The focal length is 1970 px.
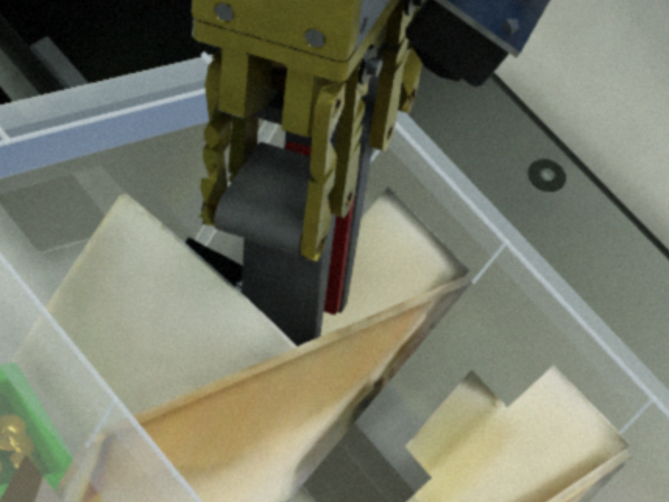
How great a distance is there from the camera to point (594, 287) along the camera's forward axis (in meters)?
0.66

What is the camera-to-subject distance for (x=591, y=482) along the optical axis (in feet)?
1.76

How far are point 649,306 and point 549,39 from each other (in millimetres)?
104

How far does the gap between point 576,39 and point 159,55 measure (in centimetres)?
14.4

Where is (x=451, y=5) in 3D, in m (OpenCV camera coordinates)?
(0.028, -0.059, 0.480)

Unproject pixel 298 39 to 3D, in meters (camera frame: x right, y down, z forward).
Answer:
(-0.008, -0.049, 0.462)

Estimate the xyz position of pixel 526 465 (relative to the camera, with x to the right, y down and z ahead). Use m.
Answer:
(0.055, 0.062, 0.575)

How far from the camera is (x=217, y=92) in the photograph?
1.590 feet

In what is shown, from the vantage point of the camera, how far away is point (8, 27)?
2.199 feet

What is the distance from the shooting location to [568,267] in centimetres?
65.9

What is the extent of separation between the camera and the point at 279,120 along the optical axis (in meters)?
0.50

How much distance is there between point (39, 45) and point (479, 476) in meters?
0.21

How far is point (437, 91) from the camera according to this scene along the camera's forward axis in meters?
0.69

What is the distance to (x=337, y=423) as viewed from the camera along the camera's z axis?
1.949ft

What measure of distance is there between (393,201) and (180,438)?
0.12 m

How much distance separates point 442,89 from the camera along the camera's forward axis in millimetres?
687

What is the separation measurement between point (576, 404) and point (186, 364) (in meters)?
0.11
